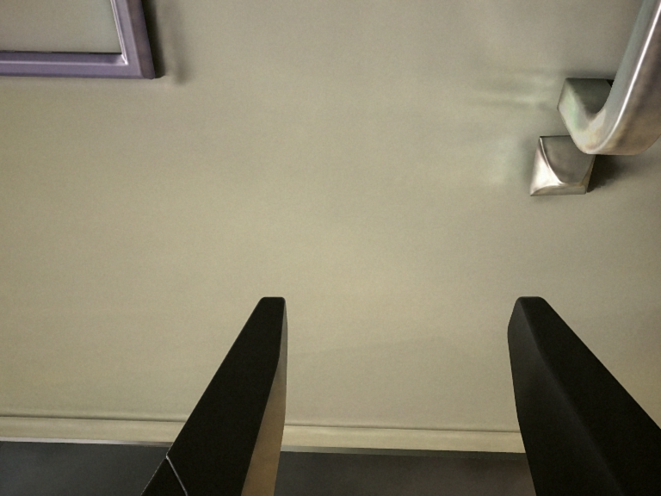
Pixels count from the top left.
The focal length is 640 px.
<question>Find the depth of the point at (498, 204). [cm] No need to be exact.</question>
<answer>16</answer>
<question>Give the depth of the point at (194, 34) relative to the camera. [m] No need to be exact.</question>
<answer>0.13</answer>
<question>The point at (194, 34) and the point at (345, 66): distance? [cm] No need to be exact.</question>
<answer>3</answer>
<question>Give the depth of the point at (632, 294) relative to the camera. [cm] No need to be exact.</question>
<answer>18</answer>
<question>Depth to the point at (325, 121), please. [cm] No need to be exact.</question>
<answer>14</answer>
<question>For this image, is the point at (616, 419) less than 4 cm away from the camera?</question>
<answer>Nope</answer>
